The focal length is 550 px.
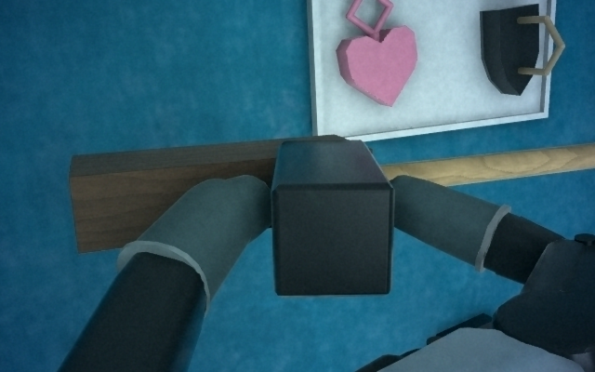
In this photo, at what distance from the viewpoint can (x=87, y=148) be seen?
0.285 meters

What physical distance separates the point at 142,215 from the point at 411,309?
27.2cm

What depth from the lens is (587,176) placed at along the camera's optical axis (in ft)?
1.358

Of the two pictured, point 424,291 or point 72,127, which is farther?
point 424,291

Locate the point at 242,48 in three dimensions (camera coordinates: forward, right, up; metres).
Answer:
(0.300, -0.030, 0.075)

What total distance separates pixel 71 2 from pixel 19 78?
4.5 cm

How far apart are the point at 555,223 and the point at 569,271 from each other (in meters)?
0.341

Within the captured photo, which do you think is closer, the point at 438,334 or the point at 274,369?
the point at 274,369

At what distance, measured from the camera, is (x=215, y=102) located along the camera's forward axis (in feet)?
0.992

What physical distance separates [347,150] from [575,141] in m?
0.308

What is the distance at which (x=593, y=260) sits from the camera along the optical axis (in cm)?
10.8

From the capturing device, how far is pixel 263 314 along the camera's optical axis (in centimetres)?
34.5

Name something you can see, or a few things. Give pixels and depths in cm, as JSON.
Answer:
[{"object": "locket", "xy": [375, 56], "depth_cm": 30.9}, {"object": "iron", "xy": [508, 68], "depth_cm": 33.8}]

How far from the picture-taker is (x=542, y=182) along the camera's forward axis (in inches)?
15.74

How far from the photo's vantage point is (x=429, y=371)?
0.261ft

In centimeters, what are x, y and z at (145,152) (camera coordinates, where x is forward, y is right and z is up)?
(17.4, -4.8, 1.0)

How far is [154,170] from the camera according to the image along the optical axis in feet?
0.502

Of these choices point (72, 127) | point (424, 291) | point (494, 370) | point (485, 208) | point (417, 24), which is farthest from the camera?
point (424, 291)
